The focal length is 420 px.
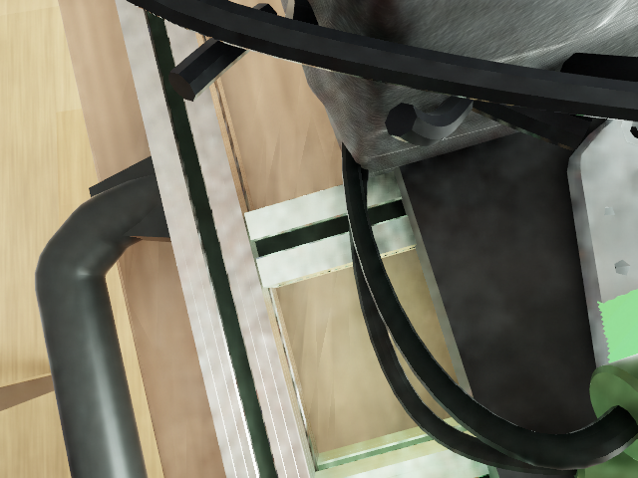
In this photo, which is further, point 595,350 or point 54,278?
point 54,278

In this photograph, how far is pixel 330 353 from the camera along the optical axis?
235 millimetres

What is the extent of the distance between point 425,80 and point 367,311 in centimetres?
12.0

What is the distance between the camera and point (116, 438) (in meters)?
0.208

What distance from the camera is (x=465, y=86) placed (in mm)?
63

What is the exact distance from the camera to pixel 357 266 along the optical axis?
17.1cm

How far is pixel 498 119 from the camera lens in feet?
0.367

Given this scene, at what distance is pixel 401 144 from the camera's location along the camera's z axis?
0.145 meters

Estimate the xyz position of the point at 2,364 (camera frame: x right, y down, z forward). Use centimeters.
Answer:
(-77.1, 30.7, 103.5)

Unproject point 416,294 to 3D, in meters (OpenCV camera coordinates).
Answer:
(0.054, 0.031, 0.235)

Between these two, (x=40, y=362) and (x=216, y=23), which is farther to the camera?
(x=40, y=362)

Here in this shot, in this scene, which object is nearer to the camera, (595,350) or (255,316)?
(595,350)

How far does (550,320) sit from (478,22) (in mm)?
143

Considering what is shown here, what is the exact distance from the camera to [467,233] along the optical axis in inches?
7.13

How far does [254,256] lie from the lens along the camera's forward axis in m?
0.208

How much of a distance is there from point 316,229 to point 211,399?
3.71 inches

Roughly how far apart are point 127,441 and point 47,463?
3.420 feet

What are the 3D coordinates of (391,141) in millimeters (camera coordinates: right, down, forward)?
(24, -32, 139)

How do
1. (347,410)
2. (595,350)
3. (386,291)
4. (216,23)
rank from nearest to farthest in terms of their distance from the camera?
(216,23) < (386,291) < (595,350) < (347,410)

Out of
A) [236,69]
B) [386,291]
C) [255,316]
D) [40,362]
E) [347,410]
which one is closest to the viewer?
[386,291]

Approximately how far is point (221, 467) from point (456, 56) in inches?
9.45

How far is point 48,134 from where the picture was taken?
1.100 meters

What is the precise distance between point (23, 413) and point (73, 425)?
105.4cm
